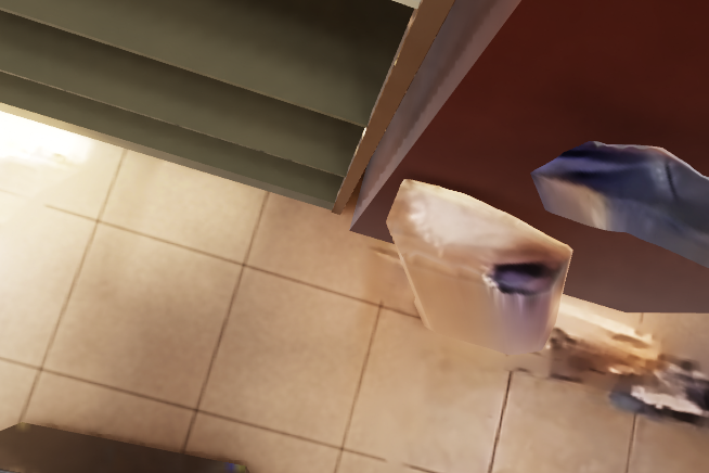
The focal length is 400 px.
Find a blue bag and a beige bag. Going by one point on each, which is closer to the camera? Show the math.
Blue bag: at (693, 227), depth ~ 31.6 cm
Beige bag: at (465, 284), depth ~ 55.4 cm
Depths: 31.6 < 55.4
Closer: blue bag
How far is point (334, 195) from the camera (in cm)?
94.6
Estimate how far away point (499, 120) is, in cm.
39.6
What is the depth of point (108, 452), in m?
0.80
